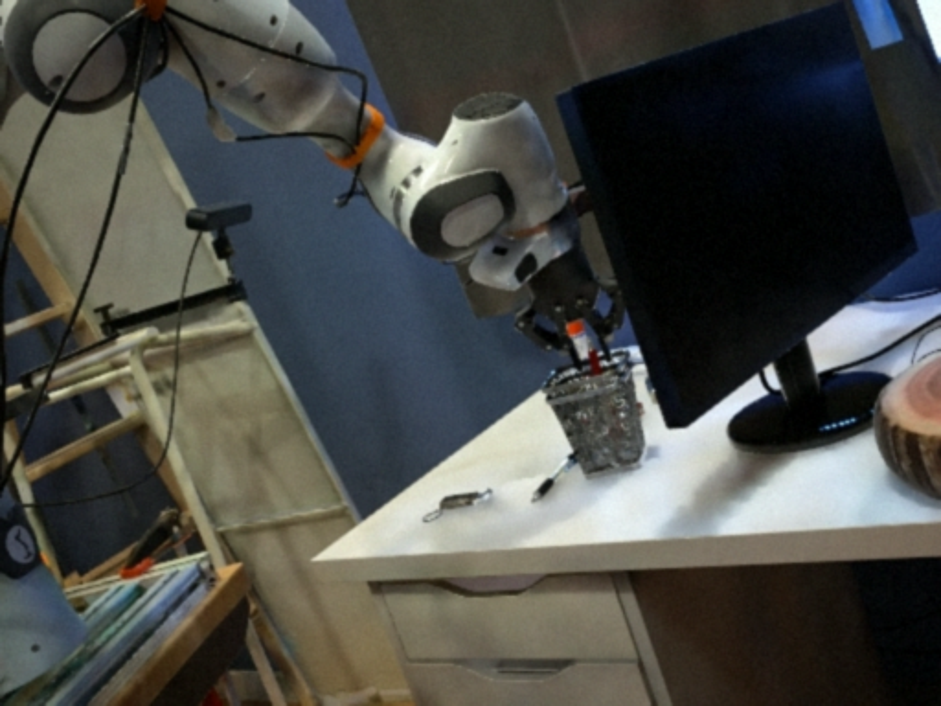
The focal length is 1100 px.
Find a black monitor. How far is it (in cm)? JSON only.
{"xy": [756, 238], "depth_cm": 112.7}
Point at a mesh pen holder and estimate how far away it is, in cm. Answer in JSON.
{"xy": [607, 469], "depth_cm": 128.2}
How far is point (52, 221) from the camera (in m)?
2.01
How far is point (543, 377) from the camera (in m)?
2.02
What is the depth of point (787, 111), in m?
1.20
